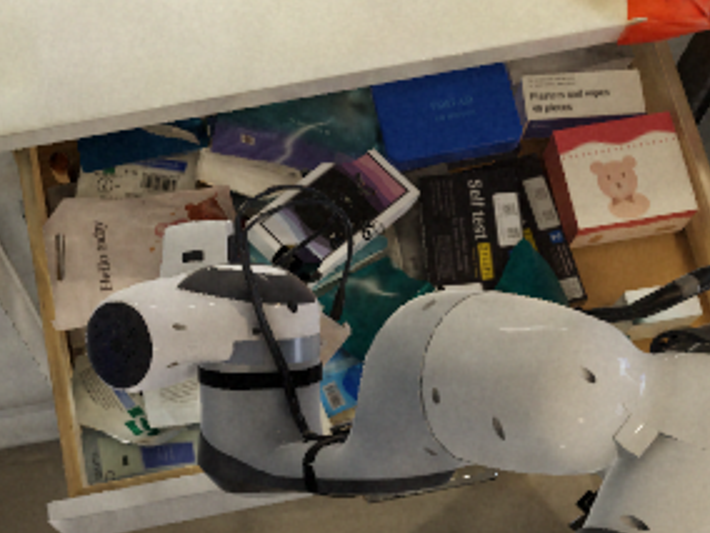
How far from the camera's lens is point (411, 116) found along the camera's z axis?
5.194ft

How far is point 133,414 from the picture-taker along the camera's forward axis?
147.7 cm

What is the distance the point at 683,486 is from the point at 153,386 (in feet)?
1.462

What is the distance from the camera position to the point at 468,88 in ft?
5.243

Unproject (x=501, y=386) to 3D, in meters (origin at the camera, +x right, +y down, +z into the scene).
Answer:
(0.084, 0.070, 0.829)

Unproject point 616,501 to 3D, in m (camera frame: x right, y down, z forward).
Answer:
(0.147, 0.133, 0.818)

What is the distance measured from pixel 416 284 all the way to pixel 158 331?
49.4cm

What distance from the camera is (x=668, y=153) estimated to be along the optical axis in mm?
1570

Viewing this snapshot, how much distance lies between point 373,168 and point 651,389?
756mm

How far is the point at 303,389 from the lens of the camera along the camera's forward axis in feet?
3.561

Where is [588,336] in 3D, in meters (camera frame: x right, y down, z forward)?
(0.133, 0.040, 0.824)

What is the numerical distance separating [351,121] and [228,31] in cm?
19.3

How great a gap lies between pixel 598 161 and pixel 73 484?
66.7cm

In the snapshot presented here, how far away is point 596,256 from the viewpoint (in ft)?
5.265

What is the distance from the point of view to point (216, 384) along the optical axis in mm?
1078

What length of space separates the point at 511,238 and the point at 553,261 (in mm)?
56

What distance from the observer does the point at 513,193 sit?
155.8 centimetres

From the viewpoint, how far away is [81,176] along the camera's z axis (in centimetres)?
155.0
